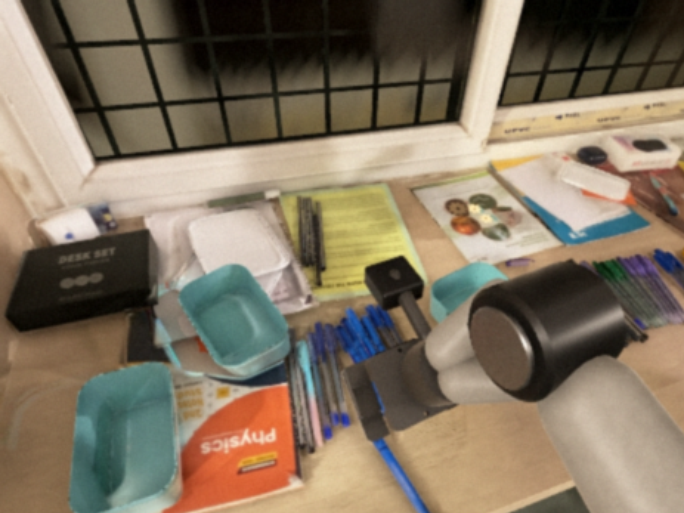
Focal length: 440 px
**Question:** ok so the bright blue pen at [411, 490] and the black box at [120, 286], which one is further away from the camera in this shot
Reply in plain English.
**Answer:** The black box, by depth.

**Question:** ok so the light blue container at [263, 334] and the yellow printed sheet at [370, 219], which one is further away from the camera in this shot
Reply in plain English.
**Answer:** The yellow printed sheet, by depth.

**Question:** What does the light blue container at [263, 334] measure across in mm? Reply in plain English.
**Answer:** Just about 94 mm.

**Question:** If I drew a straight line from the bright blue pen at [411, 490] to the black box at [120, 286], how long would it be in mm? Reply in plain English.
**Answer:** That's roughly 457 mm.

